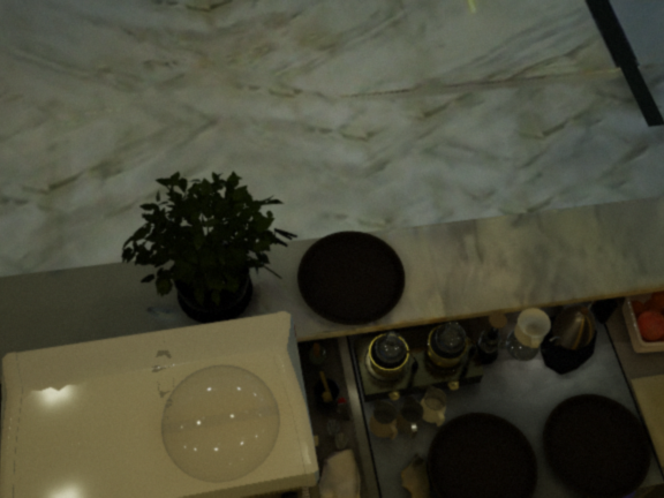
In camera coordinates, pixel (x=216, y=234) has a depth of 7.5 feet.
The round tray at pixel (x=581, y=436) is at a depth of 8.7 feet.
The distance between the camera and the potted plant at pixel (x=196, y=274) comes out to 7.7 feet.
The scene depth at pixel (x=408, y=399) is 8.5 feet.
